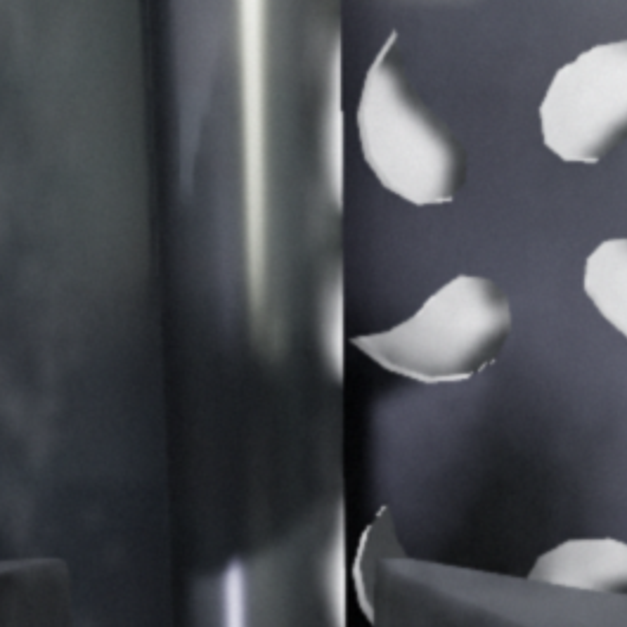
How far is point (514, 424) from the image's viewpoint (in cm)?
9.7

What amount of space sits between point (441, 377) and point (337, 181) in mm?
17

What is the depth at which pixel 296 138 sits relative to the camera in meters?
0.088

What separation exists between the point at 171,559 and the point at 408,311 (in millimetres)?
24

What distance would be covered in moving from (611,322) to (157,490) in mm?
34

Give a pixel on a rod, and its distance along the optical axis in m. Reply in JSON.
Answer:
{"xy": [251, 382], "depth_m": 0.090}

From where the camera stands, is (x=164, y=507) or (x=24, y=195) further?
(x=164, y=507)

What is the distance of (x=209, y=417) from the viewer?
9.1 cm

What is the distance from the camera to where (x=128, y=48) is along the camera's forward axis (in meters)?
0.090

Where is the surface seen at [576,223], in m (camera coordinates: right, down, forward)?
(0.017, -0.006, 0.092)

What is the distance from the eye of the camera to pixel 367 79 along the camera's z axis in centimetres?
9.6

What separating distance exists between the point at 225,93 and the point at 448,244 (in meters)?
0.020

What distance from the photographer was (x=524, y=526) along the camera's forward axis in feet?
0.322

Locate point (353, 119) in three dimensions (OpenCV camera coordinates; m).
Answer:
(0.003, -0.013, 0.096)

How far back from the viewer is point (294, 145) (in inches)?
3.45

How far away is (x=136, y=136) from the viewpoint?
0.092 meters
